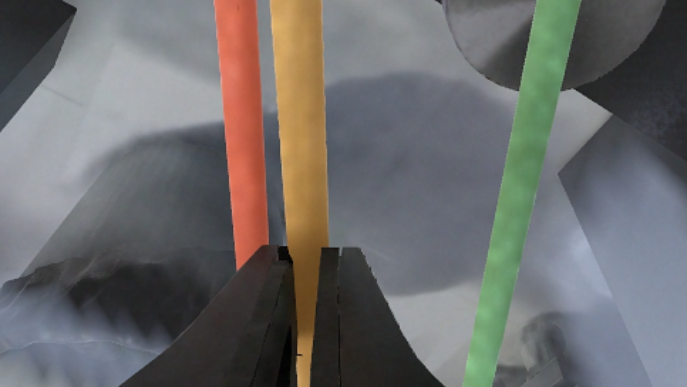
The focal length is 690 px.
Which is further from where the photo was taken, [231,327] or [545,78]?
[545,78]

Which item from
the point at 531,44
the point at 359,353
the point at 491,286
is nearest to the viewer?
the point at 359,353

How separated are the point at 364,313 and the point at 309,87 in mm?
27

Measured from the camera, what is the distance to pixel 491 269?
12.3 cm

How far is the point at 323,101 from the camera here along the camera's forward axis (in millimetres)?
86

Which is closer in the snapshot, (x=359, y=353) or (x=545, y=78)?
(x=359, y=353)

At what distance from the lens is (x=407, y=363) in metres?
0.066

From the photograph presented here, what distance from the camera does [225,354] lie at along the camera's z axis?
68 mm

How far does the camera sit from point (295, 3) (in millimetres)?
76

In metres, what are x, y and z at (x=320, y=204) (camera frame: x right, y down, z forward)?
(-0.003, 0.001, 0.093)

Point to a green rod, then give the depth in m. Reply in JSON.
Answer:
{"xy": [556, 7], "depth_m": 0.095}

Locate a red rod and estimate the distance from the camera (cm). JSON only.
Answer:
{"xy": [248, 221], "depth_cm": 11.6}

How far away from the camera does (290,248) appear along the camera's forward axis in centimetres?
9.8

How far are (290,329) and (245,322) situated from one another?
0.070ft

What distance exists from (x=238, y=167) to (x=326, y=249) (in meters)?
0.025

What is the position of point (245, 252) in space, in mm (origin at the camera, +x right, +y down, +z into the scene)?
(-17, 10, 119)

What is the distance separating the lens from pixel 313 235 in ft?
0.312

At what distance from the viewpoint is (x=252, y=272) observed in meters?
0.091
